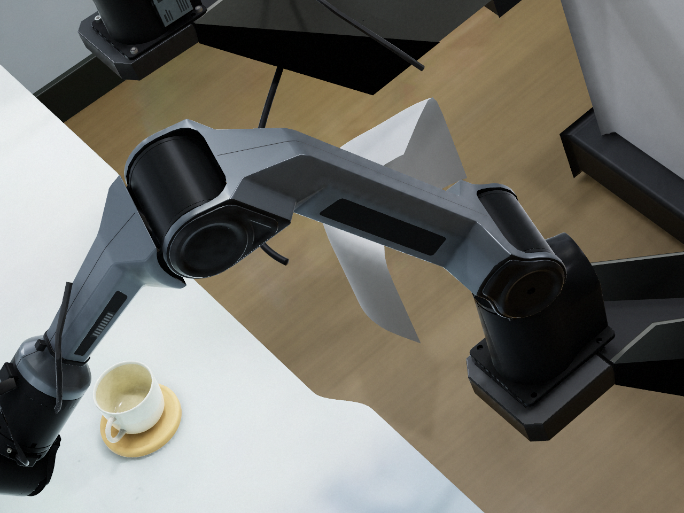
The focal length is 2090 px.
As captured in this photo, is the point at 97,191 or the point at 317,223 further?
the point at 317,223

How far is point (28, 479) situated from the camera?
1515 millimetres

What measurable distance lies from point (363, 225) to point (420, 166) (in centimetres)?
105.4

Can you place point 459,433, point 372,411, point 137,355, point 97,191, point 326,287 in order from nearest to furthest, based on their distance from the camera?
point 372,411
point 137,355
point 97,191
point 459,433
point 326,287

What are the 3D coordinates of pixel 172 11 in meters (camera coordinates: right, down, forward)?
(-0.166, -0.240, 2.043)

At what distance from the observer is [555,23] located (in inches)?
118.92

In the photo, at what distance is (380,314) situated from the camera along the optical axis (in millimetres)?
2438

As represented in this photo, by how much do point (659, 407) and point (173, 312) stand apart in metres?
0.89

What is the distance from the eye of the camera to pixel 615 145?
8.936ft

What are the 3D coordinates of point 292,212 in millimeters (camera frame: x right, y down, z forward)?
(-34, -30, 1424)

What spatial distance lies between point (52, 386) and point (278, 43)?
0.77 m

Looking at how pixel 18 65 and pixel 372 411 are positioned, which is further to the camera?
pixel 18 65

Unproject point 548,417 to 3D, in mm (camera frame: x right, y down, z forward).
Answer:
(163, 128, 1653)

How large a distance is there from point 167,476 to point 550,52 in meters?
1.39

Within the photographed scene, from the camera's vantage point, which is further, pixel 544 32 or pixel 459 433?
pixel 544 32

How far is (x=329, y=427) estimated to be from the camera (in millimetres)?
1740

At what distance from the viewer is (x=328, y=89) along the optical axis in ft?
10.08

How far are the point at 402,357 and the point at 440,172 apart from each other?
0.965ft

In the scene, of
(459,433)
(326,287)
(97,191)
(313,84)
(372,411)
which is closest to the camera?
(372,411)

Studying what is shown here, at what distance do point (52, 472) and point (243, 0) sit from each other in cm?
71.3

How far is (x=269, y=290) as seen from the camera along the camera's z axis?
9.401 feet

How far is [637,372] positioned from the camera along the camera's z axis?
1.69 metres

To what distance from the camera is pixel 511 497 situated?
2.54 m
